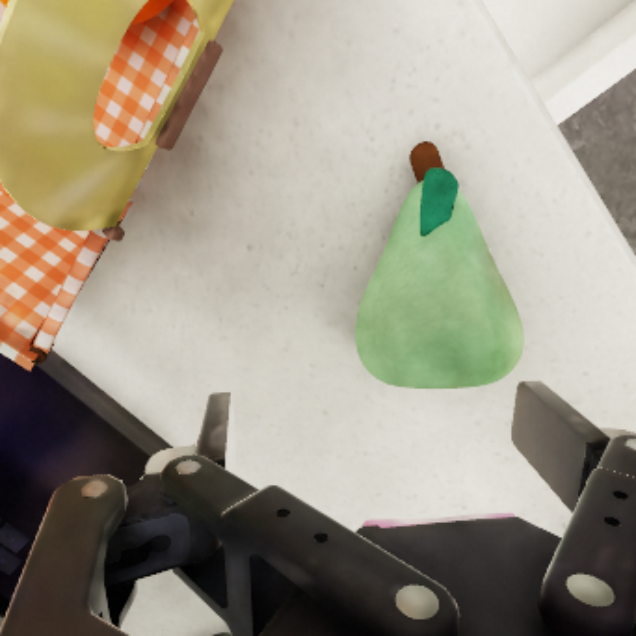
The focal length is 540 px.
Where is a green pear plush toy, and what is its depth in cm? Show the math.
Pixel: (463, 328)
Opposite edges: (359, 307), (488, 248)
Size in pixels = sqrt((488 - 359)^2 + (307 - 248)^2) = 142 px
Real size: about 5.3 cm
Distance = focal length * real size / size in pixels = 540 * 5.3 / 142 = 20.2 cm
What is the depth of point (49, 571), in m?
0.087
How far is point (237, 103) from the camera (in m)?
0.215
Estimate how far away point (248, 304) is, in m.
0.248
